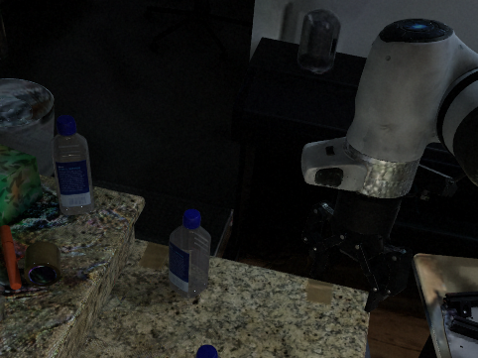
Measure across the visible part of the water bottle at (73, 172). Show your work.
True size ≈ 6.1 cm
Opposite edges: (54, 175), (91, 170)
Size in the image = √((91 - 54)² + (175 - 170)²) = 37 px
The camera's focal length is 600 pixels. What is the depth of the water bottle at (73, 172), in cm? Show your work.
Depth = focal length × true size / size in the image = 600 × 6.1 / 37 = 98.9 cm
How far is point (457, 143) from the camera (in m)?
0.600
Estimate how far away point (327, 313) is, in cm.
113.0
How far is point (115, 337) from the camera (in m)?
1.041
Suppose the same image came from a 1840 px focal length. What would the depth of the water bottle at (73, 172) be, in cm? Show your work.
Depth = focal length × true size / size in the image = 1840 × 6.1 / 37 = 303.4 cm
